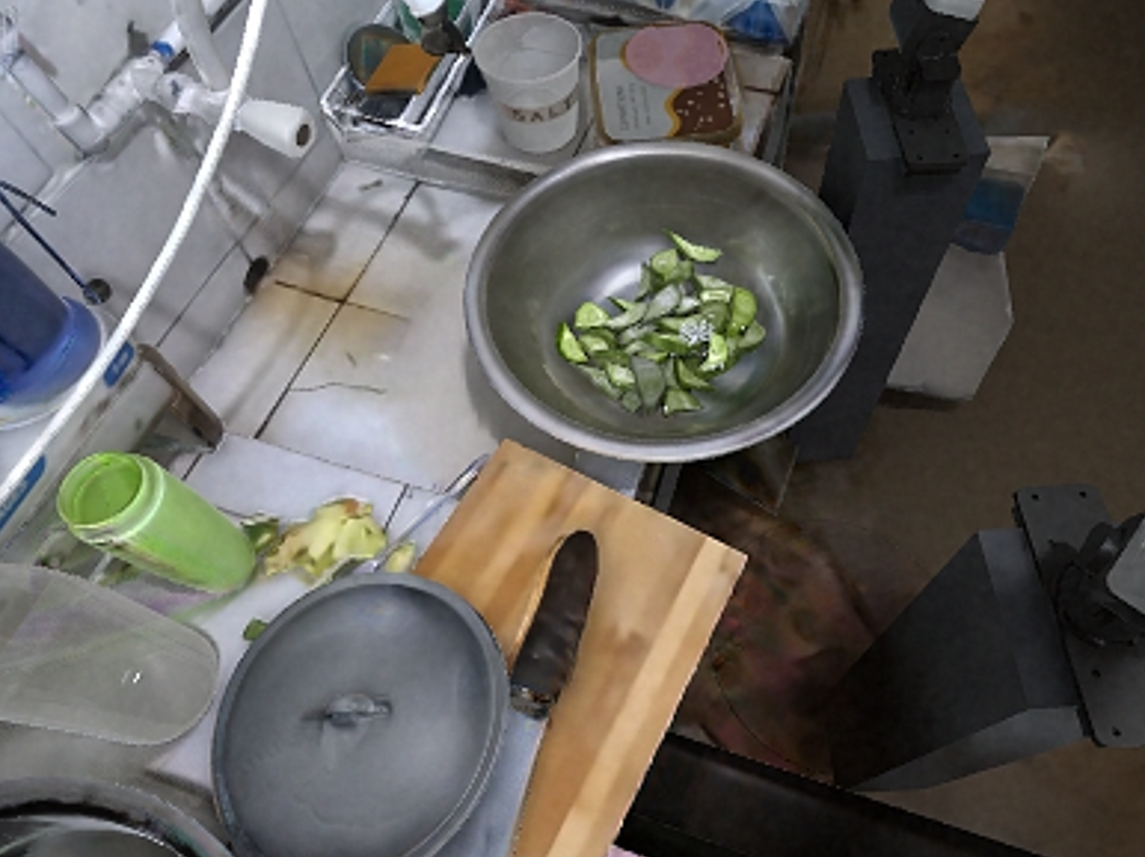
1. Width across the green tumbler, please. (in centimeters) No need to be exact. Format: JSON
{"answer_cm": 7}
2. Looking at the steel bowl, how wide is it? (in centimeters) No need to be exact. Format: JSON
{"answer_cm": 34}
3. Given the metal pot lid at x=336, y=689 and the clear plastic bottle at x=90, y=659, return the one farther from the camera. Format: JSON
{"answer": "metal pot lid"}
